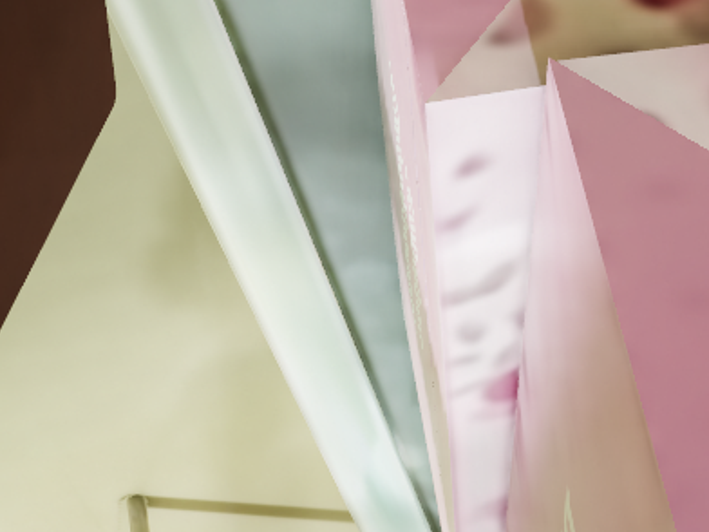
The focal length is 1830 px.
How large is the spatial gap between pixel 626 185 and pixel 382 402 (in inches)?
7.98

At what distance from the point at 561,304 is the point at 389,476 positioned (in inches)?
8.07

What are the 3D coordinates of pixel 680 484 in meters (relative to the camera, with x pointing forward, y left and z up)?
(0.149, -0.027, -0.018)

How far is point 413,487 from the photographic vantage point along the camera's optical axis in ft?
1.299

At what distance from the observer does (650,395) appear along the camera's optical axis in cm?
15.4

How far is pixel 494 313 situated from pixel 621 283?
5.6 cm

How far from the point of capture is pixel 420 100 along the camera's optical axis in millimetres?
191

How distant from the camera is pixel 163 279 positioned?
1530 millimetres

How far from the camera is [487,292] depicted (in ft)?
0.698

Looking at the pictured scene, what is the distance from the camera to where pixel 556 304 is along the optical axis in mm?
191

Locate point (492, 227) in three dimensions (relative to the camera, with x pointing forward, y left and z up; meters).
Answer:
(0.203, -0.015, 0.004)

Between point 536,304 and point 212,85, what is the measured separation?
9.5 cm

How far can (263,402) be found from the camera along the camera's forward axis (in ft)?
5.587

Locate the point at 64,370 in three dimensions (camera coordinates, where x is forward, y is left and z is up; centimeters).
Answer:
(161.9, 25.1, -9.0)

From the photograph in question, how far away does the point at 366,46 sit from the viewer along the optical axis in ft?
0.925

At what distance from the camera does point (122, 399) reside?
166.8 cm

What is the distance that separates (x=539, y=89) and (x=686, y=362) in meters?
0.040
